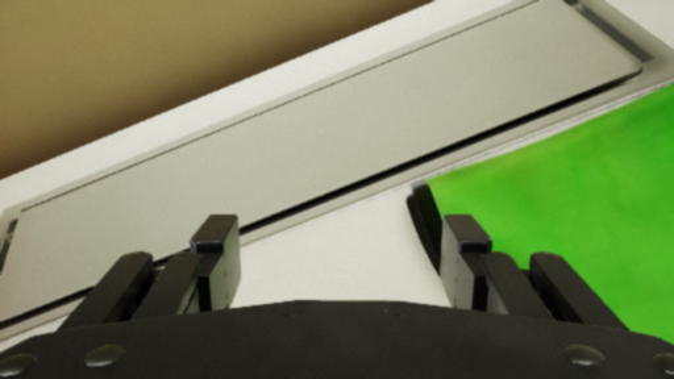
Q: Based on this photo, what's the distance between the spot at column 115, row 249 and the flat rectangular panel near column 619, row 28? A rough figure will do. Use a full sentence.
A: Taking depth into account, the spot at column 115, row 249 and the flat rectangular panel near column 619, row 28 are 15 inches apart.
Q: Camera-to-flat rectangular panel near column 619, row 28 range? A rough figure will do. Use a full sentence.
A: In this image, the depth of the flat rectangular panel near column 619, row 28 is roughly 14 inches.
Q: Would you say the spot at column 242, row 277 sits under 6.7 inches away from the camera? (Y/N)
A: N
